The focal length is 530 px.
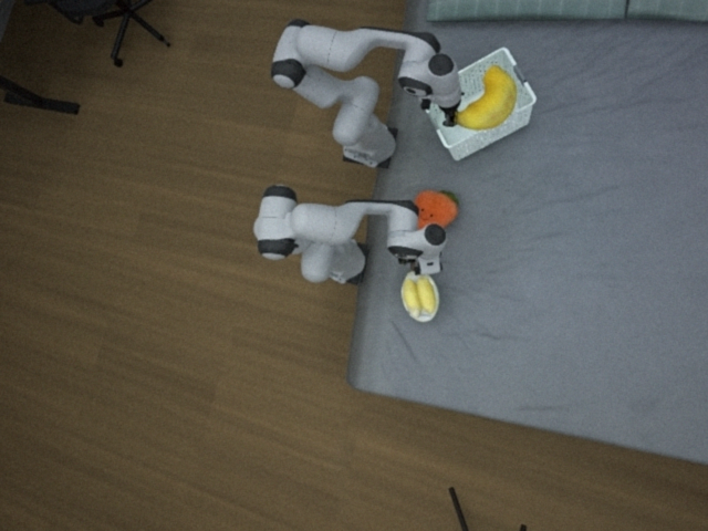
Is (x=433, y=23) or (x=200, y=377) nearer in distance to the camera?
(x=433, y=23)

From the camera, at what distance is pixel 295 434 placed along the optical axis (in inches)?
106.31

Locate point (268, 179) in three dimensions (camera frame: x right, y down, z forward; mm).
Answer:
(-484, -484, 2986)

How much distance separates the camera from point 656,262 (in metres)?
1.845

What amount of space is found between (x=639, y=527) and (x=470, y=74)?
1.965m

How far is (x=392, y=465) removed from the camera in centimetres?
253.5

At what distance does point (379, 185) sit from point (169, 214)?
1529mm

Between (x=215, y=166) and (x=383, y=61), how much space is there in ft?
3.712

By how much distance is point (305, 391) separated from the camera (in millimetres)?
2722

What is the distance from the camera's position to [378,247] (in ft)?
7.074

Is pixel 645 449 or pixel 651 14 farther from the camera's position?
pixel 651 14

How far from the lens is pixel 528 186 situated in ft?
6.615

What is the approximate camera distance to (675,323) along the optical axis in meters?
1.804

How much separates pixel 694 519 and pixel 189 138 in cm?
315.1

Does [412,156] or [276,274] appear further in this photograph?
[276,274]

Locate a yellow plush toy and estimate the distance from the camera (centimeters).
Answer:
[505, 90], 172.7 centimeters

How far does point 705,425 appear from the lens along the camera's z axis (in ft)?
5.747

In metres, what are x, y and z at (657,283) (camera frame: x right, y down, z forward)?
(1.052, 0.063, 1.834)
